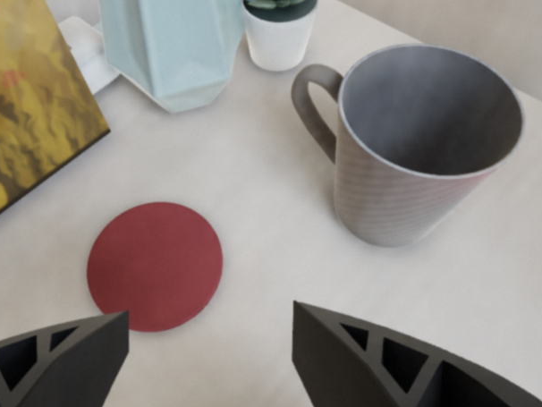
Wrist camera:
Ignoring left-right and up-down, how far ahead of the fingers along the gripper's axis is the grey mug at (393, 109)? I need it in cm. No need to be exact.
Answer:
About 19 cm along the axis.
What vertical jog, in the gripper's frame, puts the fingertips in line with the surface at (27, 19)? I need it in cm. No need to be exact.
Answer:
For the arm to point straight at the surface at (27, 19), its up/down shift in the tool frame is 11 cm up.
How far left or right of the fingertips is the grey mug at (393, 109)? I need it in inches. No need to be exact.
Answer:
It's 5 in to the right.
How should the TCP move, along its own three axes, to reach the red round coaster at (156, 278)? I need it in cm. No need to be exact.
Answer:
The gripper should go 3 cm to the left, 5 cm down and 18 cm forward.
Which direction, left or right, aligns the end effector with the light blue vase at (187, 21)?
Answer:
Confirmed: left.
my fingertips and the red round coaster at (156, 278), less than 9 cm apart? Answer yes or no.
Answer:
no
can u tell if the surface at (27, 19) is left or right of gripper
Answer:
Left, that's it.
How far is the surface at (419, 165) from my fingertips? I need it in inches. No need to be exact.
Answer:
The gap is 10 in.
